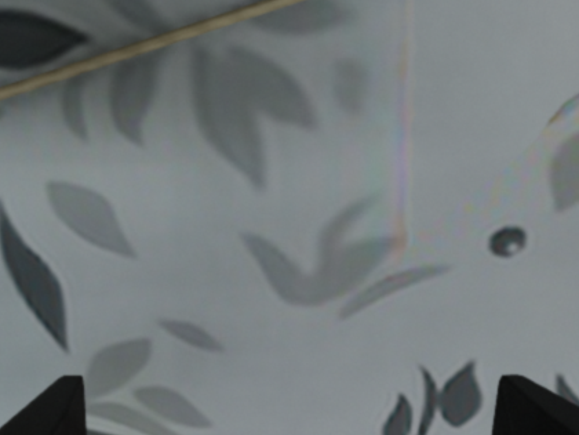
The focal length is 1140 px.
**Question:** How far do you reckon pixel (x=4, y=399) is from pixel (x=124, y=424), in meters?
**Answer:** 0.033 meters

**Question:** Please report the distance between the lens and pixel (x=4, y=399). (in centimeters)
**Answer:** 30.2 centimeters

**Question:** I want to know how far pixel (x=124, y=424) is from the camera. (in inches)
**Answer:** 12.1 inches

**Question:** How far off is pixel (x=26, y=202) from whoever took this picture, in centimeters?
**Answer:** 27.4 centimeters

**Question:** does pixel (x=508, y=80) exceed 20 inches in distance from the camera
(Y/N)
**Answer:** N

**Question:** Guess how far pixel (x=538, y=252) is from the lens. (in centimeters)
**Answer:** 29.0 centimeters

